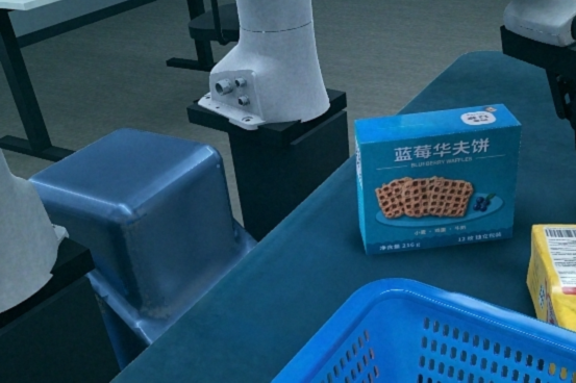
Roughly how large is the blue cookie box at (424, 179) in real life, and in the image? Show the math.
Actual size ≈ 16.5 cm
Endpoints: (357, 187), (517, 170)
Size in the image = √((517 − 357)² + (187 − 170)²) = 161 px
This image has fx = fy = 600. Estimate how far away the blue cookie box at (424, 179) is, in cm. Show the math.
Depth = focal length × actual size ÷ size in the image = 600 × 16.5 ÷ 161 = 61.5 cm
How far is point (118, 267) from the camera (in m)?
0.764
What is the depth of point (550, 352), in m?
0.389
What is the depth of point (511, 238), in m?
0.661
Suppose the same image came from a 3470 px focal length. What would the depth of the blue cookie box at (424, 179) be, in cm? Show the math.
Depth = focal length × actual size ÷ size in the image = 3470 × 16.5 ÷ 161 = 355.6 cm
